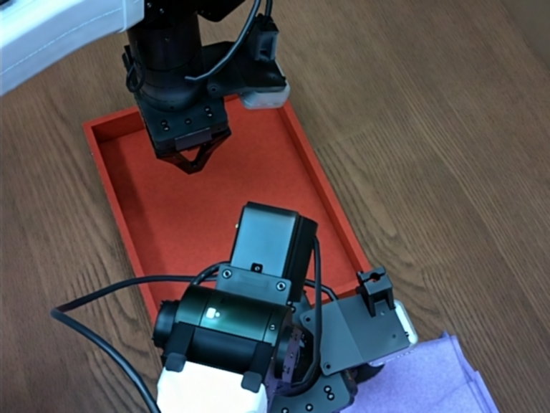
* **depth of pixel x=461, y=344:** 1019 mm
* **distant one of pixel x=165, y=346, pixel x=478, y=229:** Pixel x=478, y=229
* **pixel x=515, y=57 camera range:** 1202 mm
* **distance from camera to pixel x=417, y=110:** 1168 mm
